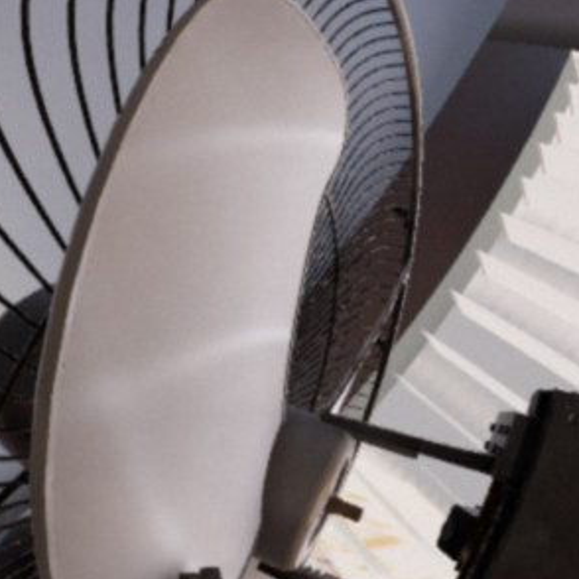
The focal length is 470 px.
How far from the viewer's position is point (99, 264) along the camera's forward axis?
0.138ft

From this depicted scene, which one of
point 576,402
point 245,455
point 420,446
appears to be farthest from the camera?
point 420,446

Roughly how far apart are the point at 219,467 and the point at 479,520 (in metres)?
0.147

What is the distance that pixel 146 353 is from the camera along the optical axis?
55 mm

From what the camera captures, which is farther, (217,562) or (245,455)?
(245,455)

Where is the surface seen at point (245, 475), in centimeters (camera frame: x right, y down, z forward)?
(-1.1, 5.4, 12.8)

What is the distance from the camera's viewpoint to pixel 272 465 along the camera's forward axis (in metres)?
0.170

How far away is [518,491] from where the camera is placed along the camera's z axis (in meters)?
0.158

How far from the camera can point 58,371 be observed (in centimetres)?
3.5

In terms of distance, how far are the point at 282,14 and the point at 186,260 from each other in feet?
0.243

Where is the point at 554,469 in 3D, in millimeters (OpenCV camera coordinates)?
(102, 66, 150)

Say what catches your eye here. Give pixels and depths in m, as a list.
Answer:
- fan blades [148, 343]: 0.055 m

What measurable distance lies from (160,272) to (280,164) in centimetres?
6.8

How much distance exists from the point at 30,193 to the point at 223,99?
0.040 meters

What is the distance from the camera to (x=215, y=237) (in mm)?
77

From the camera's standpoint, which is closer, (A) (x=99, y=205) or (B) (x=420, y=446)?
(A) (x=99, y=205)

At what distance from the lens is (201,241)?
7.0cm

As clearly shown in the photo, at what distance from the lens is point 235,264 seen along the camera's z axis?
0.090 meters
